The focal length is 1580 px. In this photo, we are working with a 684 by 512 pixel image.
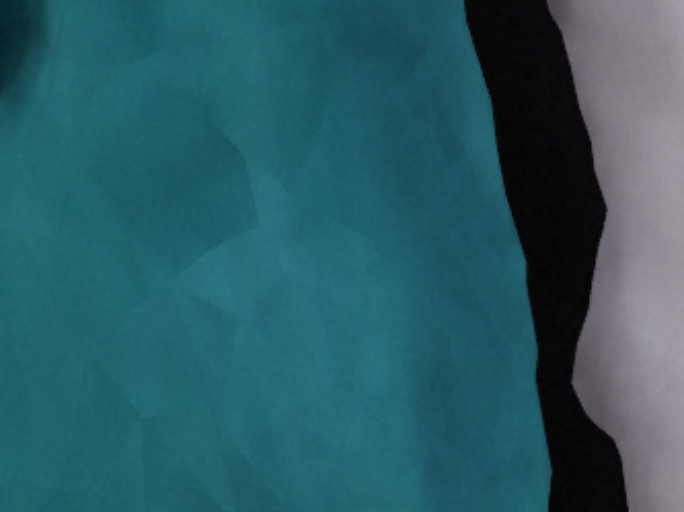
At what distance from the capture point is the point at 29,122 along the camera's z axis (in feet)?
0.481

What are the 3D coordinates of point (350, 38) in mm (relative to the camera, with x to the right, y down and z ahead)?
(1, -16, 122)

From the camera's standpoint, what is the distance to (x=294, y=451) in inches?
4.99

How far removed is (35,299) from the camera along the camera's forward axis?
14.8 cm

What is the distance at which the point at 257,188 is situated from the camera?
0.127 metres

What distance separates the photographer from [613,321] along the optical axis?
0.735 feet

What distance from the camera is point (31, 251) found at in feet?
0.482

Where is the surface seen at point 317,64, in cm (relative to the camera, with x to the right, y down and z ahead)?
(-0.2, -1.4, 12.2)

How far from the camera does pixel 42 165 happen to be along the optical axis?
14.4 cm

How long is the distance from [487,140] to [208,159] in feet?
0.075

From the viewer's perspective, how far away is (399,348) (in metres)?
0.123

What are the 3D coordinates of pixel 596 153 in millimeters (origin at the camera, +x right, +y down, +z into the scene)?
(35, -14, 218)

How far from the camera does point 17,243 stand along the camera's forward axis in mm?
149
